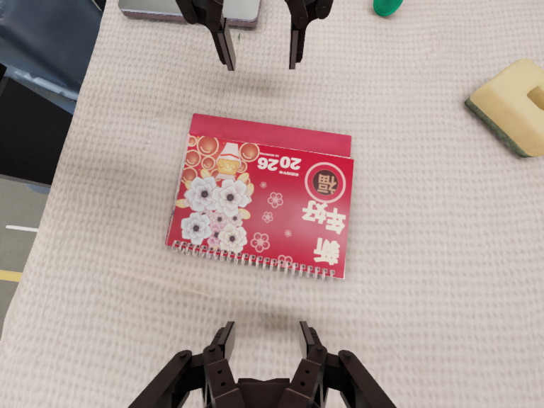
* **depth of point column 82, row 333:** 0.20 m
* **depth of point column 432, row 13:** 0.27 m
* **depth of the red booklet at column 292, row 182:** 0.21 m
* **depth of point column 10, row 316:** 0.20 m
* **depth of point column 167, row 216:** 0.22 m
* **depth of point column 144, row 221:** 0.22 m
